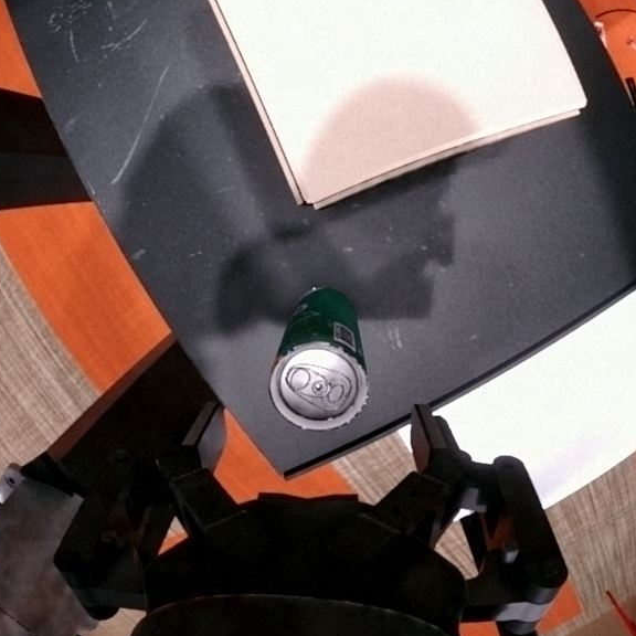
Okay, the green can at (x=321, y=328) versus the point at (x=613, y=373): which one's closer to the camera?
green can at (x=321, y=328)

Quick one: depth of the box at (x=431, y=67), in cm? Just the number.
18

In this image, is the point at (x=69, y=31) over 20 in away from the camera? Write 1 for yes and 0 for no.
0

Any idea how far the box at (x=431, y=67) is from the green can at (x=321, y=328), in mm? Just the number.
158

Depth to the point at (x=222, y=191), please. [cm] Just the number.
30

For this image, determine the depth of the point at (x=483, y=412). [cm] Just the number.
35

